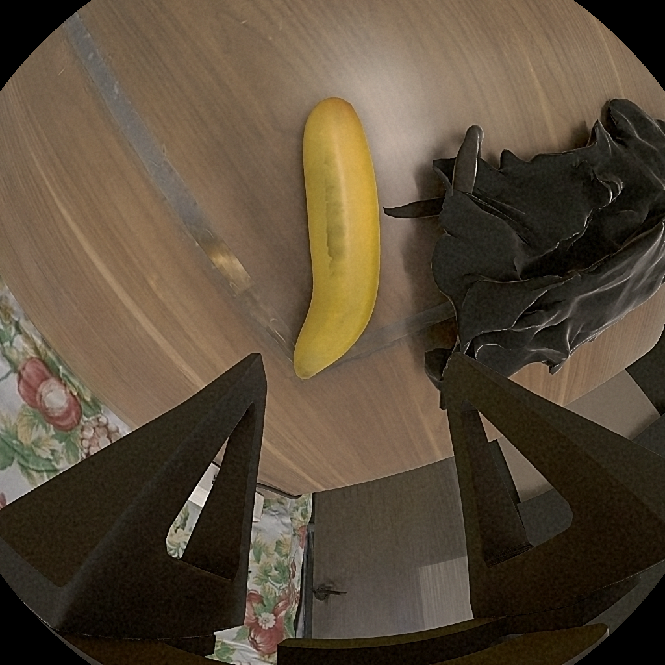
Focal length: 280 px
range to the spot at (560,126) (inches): 4
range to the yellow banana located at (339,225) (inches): 5
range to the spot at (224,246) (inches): 7
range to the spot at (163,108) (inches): 4
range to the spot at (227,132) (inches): 5
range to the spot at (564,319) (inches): 5
